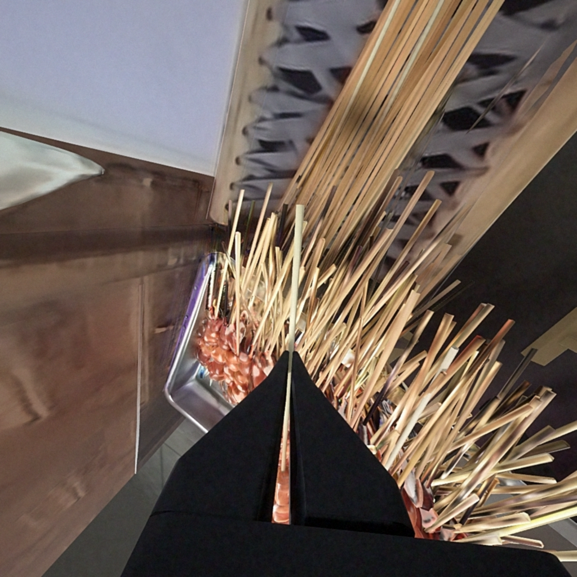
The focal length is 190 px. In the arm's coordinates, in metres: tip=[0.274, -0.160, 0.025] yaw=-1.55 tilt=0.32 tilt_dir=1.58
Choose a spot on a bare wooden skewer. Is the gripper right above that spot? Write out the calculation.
Bare wooden skewer: at (341, 199)
Where the gripper would land: (306, 328)
Gap right in the picture ≈ 0.003 m
Gap up in the picture ≈ 0.095 m
Picture right, in the arm's axes = (cos(yaw), sin(yaw)) = (cos(-1.55), sin(-1.55)) = (0.021, -1.000)
Picture up, in the arm's axes = (-sin(yaw), cos(yaw)) = (1.000, 0.021)
Move = gap right × picture right + gap up × picture up = 0.003 × (0.021, -1.000) + 0.095 × (1.000, 0.021) = (0.095, -0.001) m
Goal = tip + move = (0.274, -0.160) + (0.095, -0.001) = (0.369, -0.161) m
Distance to move = √(0.095² + (-0.001)²) = 0.095 m
Lined up (within 0.02 m)? 0.095 ≥ 0.02, so no
